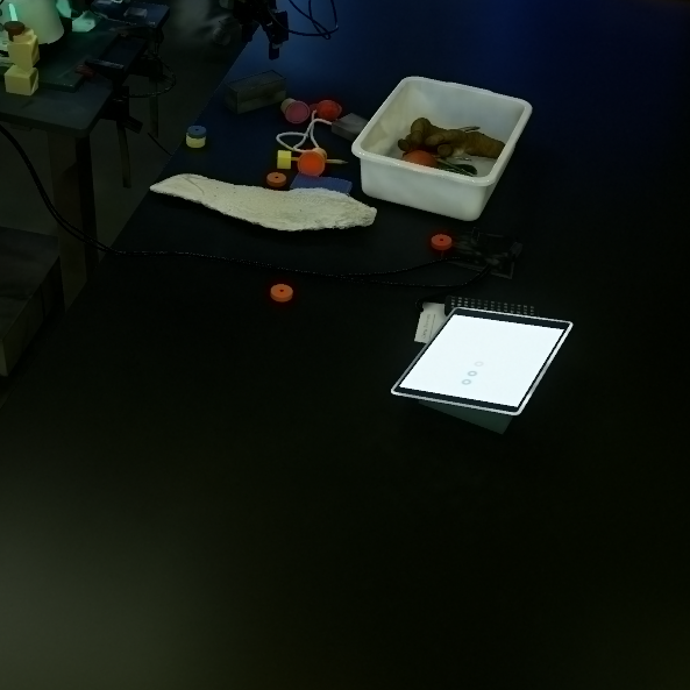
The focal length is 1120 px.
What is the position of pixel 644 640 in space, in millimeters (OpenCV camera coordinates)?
(361, 357, 1352)

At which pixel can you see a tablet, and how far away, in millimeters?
[482,378], 1605 millimeters

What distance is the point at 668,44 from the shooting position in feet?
9.10

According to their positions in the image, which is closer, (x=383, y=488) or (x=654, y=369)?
(x=383, y=488)

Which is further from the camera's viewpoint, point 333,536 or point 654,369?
point 654,369

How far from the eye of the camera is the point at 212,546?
141.5 centimetres

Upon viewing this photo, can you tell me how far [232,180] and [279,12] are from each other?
0.36m

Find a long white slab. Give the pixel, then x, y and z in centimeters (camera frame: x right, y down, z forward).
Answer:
[296, 214], at (-8.6, -22.9, 197.3)

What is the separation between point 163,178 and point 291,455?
2.501 feet

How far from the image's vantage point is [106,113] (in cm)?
216.8

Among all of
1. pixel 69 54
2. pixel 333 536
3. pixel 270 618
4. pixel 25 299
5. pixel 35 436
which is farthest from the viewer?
pixel 25 299

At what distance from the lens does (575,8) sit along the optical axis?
2911 millimetres

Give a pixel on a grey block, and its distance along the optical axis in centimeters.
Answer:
[248, 106], 232.1 centimeters

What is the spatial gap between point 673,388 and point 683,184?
0.65 meters

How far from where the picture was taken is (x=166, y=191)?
2007 mm

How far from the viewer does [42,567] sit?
136.8 centimetres

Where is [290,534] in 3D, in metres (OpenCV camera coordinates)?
(-0.070, 0.243, 1.440)

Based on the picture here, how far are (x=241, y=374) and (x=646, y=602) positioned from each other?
662mm

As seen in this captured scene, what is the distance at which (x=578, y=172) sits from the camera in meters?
2.24

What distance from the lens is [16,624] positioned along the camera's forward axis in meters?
1.30
